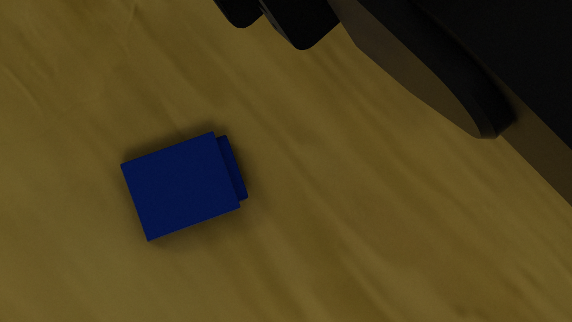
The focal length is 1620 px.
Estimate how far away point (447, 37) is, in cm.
44.4
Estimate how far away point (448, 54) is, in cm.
44.1
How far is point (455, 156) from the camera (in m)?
0.67
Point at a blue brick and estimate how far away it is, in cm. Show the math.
Location: (168, 178)
Endpoints: (133, 203), (237, 165)
Apparent size = √((237 − 133)² + (203 − 165)²) = 111 px
True size ≈ 4.4 cm
Distance from the camera = focal length × true size ÷ apparent size = 1620 × 4.4 ÷ 111 = 64.2 cm
